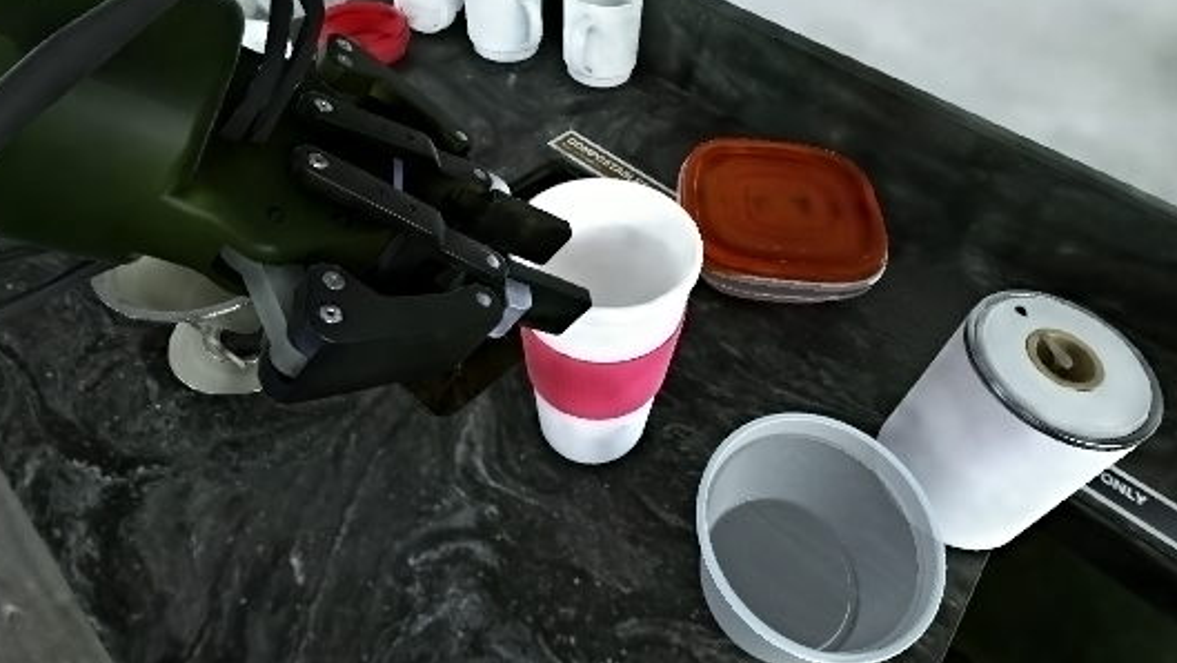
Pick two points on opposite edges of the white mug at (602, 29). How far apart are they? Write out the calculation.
Actual span ≈ 7.3 cm
Edges: (565, 28), (638, 31)
Span in pixels = √((638 - 565)² + (31 - 28)²) = 73 px
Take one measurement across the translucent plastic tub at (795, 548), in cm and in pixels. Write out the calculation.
Actual span ≈ 11.7 cm
Edges: (698, 540), (942, 540)
Span in pixels = 942 - 698 = 244 px
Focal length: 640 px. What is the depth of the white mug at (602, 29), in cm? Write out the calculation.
Depth = focal length · actual span / span in pixels = 640 · 7.3 / 73 = 64.0 cm
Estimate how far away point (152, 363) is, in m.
0.409
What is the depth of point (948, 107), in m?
0.533
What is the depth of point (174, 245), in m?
0.150
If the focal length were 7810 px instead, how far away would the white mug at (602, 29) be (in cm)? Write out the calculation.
Depth = focal length · actual span / span in pixels = 7810 · 7.3 / 73 = 781.0 cm
